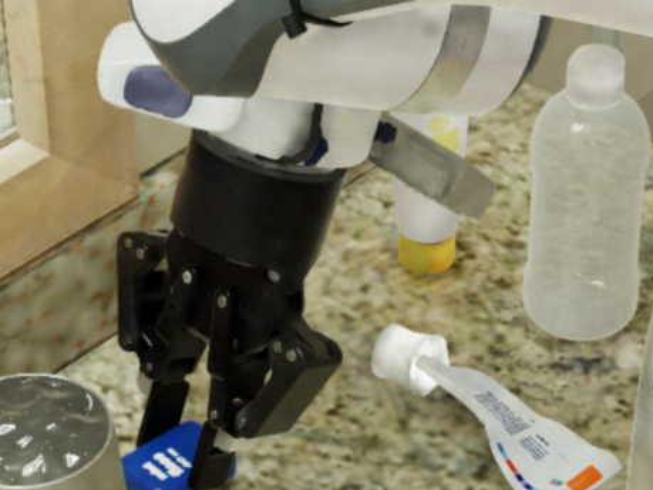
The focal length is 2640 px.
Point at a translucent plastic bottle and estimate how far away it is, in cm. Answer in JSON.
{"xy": [599, 272], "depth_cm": 136.0}
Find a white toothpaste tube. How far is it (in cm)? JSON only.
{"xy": [532, 462], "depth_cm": 131.1}
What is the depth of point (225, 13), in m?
1.03
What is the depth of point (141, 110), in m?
1.19
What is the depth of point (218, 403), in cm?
125.6
